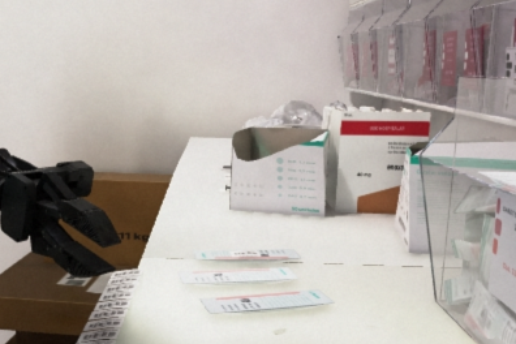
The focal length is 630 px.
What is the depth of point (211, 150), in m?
1.68
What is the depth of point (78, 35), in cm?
192.8
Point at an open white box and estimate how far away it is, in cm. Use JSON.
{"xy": [292, 167], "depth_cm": 95.6}
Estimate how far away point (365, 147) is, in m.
0.98
